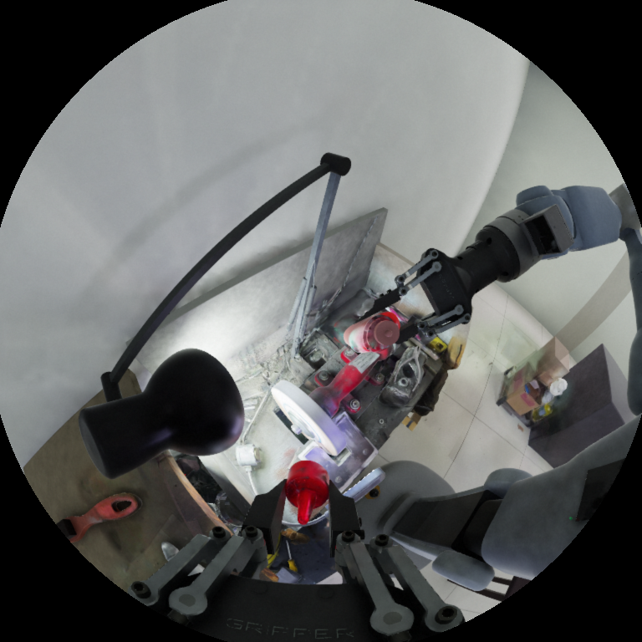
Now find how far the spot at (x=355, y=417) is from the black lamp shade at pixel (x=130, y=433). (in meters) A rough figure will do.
0.33 meters
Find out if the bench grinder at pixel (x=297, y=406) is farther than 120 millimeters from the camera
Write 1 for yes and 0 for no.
1
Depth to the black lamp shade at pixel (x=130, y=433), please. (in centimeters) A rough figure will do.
11 centimeters
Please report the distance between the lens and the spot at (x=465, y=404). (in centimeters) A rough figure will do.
128 centimeters
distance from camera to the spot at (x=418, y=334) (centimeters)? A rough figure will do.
50 centimeters
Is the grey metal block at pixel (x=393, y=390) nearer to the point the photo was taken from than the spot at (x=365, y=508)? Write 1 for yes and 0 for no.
1
